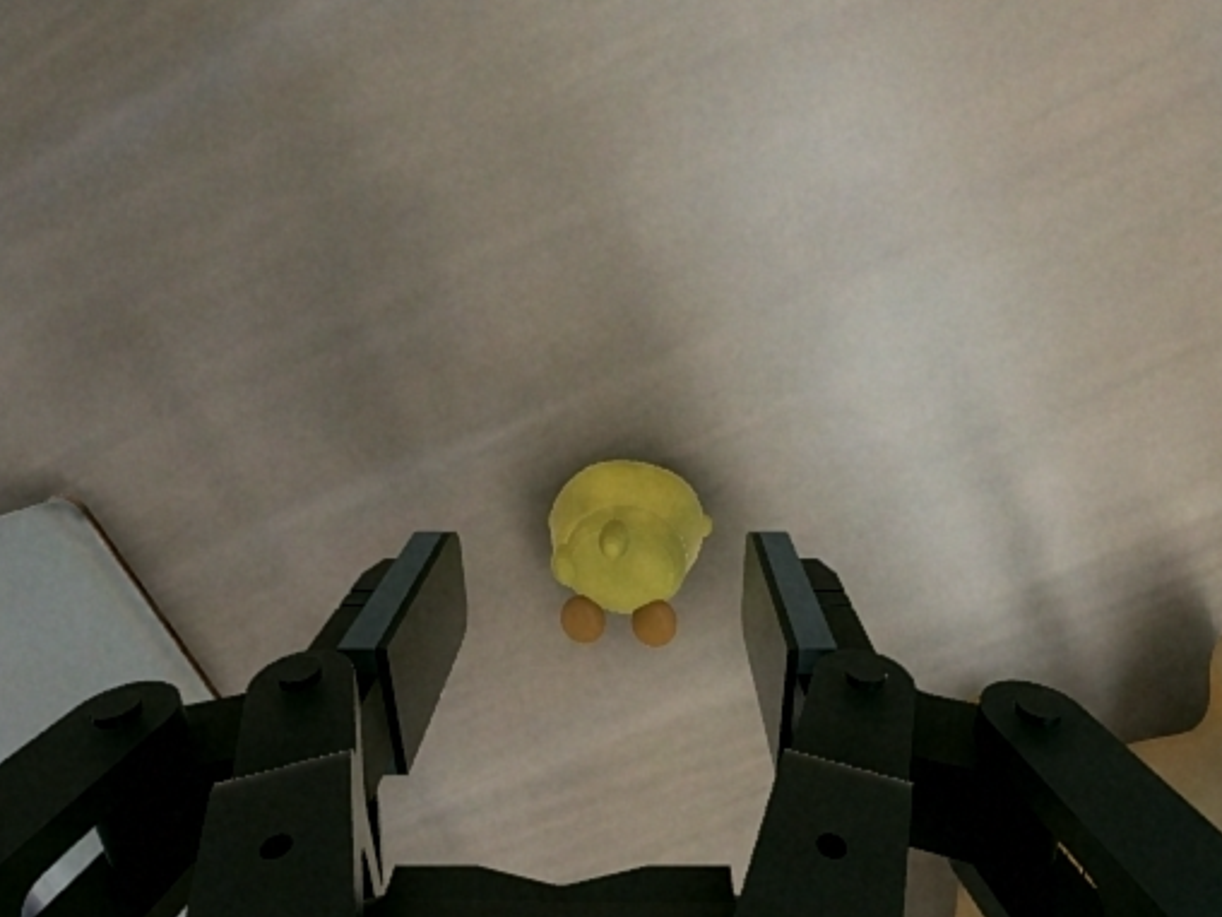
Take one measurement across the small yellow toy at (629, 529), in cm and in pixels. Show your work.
True size ~ 3.2 cm
Edges: (626, 613), (632, 462)
Size in pixels = sqrt((632 - 626)**2 + (613 - 462)**2) = 151 px
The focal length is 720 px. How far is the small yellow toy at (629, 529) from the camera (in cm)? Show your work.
Depth = focal length * true size / size in pixels = 720 * 3.2 / 151 = 15.3 cm
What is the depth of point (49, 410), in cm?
16.8
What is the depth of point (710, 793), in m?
0.190
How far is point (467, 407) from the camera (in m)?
0.166
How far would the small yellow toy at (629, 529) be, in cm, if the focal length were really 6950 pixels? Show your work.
Depth = focal length * true size / size in pixels = 6950 * 3.2 / 151 = 147.3 cm
